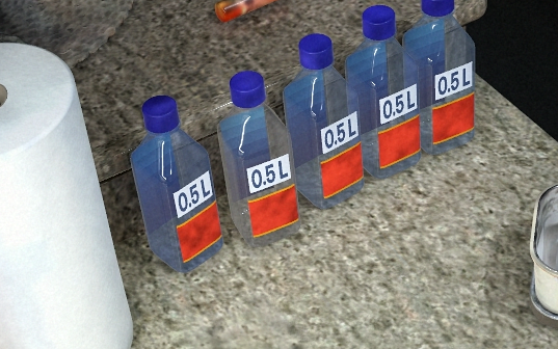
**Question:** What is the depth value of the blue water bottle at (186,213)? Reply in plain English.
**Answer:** The depth of the blue water bottle at (186,213) is 1.22 m.

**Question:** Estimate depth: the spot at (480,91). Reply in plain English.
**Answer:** By my estimate, the spot at (480,91) is 1.42 m from the camera.

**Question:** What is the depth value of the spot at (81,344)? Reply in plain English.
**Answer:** The spot at (81,344) has a depth from the camera of 1.13 m.

